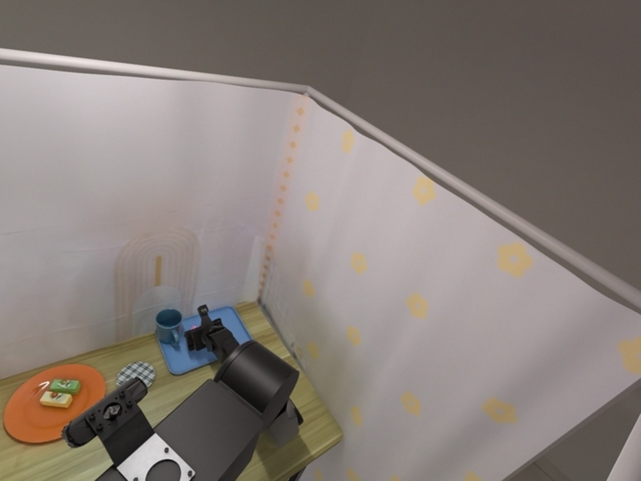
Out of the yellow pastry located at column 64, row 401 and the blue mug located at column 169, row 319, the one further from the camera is the blue mug.
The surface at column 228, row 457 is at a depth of 45.8 cm.
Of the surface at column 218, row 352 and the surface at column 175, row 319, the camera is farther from the surface at column 175, row 319.
